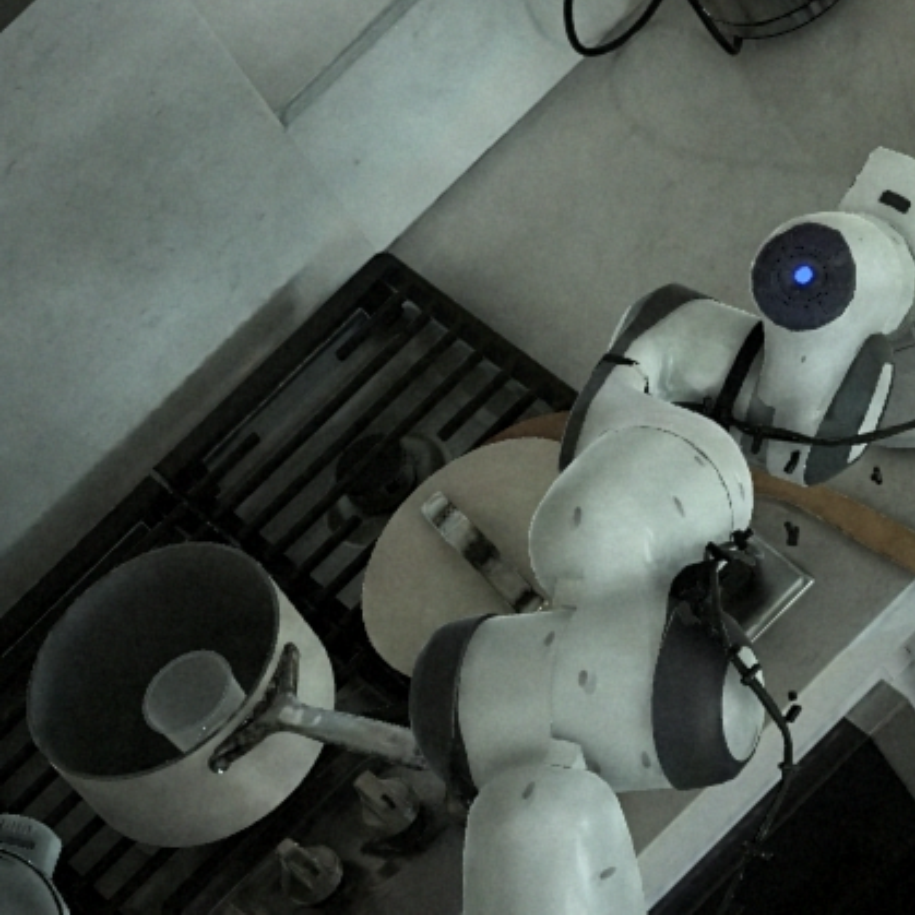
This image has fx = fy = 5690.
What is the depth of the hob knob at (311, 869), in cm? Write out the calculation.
Actual size ~ 4.3 cm
Edges: (307, 847), (319, 908)
Apparent size = sqrt((319 - 307)**2 + (908 - 847)**2) = 62 px
Distance from the camera = focal length * actual size / apparent size = 5690 * 4.3 / 62 = 394.6 cm
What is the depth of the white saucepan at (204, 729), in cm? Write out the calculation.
Actual size ~ 19.4 cm
Edges: (105, 820), (312, 630)
Apparent size = sqrt((312 - 105)**2 + (820 - 630)**2) = 281 px
Distance from the camera = focal length * actual size / apparent size = 5690 * 19.4 / 281 = 392.8 cm
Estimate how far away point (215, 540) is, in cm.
416.1
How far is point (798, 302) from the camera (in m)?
3.664
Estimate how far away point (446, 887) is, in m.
3.906
